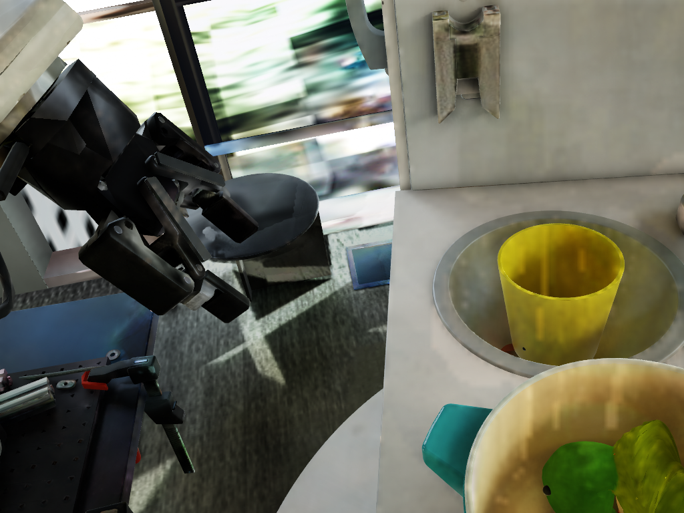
**Question:** More than 100 centimeters between the camera and the yellow cup seen at 546,293? Answer yes or no.
**Answer:** No.

**Question:** Length of the straight line joining point 465,234 and the yellow cup seen at 546,293? Tell me briefly.
**Answer:** I'd say 7.2 centimeters.

**Question:** How far back from the lens is point 551,271? Tell me briefly.
**Answer:** Somewhere near 46.5 centimeters.

**Question:** please estimate depth for point 652,429
Tell me briefly.
**Answer:** 26.1 centimeters from the camera.

**Question:** What's the camera depth reading for point 646,109? Tell me briefly.
**Answer:** I'd say 47.8 centimeters.

**Question:** Seen from the camera, which is farther off, point 133,189 or point 465,234? Tell me briefly.
**Answer:** The more distant is point 465,234.

